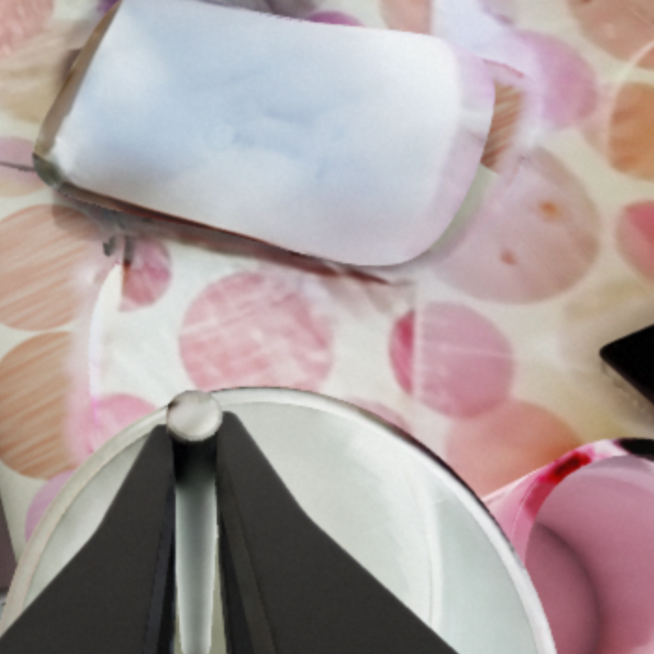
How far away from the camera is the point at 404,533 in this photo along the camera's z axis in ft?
0.516

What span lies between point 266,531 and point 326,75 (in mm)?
263

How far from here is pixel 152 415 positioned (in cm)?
12.1

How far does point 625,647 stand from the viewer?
25.2 cm

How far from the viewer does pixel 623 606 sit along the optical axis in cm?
25.7

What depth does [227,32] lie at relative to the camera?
30.7 cm

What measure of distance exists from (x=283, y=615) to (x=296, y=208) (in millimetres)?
239

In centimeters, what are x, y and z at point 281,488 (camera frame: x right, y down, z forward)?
(-0.6, 1.8, 8.5)

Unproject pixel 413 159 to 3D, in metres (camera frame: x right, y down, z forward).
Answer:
(0.034, -0.071, 0.296)

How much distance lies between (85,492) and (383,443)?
0.052 m

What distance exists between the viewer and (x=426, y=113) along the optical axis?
301 mm

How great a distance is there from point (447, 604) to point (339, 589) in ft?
0.301

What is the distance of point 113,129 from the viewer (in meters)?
0.277

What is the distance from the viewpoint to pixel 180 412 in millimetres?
102

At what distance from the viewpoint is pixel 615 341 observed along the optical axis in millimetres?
297

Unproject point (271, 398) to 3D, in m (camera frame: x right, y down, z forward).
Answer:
(-0.011, 0.012, 0.125)

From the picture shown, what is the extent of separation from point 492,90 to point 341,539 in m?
0.209
